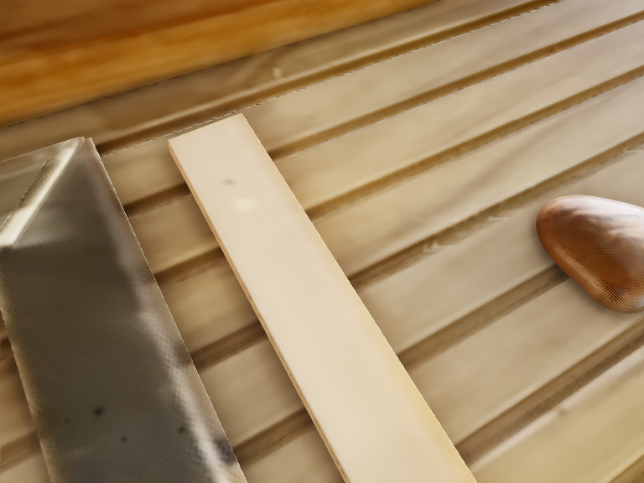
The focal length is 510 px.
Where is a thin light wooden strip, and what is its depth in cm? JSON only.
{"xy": [242, 203], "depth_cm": 17.4}
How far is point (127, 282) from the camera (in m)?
0.159
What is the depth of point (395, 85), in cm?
22.1
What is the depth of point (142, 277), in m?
0.160
